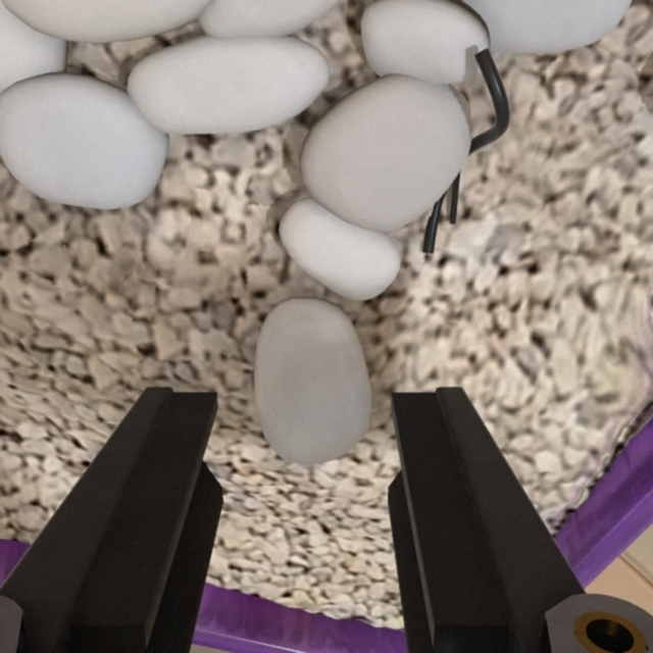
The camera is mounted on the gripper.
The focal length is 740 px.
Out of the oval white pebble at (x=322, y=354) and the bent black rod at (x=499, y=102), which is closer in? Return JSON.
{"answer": "bent black rod"}
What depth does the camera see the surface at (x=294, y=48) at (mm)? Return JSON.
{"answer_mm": 114}
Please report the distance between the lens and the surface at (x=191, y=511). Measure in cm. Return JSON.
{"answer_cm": 11.6}
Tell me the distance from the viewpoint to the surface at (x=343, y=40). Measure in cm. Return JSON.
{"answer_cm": 12.1}
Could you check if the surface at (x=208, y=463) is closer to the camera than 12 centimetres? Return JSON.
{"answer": false}
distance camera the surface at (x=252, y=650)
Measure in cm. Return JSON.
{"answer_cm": 18.6}
